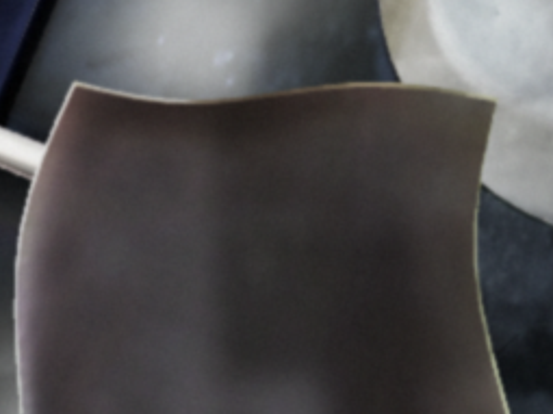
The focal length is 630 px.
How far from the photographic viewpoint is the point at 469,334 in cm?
9.5

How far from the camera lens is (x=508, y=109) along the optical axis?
402mm

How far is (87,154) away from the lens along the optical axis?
0.327 ft

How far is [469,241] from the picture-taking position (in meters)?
0.098

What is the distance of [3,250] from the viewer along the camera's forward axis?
0.657 ft

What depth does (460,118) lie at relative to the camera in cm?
10.1

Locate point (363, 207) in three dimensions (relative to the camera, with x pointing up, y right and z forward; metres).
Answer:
(0.000, 0.013, 0.098)

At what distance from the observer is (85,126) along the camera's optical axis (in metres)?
0.100

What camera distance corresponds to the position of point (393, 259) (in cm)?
9.7

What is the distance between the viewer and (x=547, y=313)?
205mm

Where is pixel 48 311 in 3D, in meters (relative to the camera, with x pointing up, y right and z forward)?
(-0.015, -0.034, 0.095)

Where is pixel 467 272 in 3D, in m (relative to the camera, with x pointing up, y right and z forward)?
(-0.009, 0.028, 0.097)
